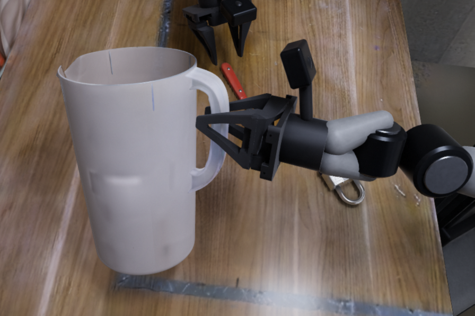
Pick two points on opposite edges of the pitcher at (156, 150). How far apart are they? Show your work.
Real size ≈ 28.7 cm
Edges: (133, 47), (182, 260)
Size in the image = √((182 - 133)² + (260 - 47)²) = 219 px
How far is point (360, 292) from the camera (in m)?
0.729
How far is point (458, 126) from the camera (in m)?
1.945
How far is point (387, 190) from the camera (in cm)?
82.0
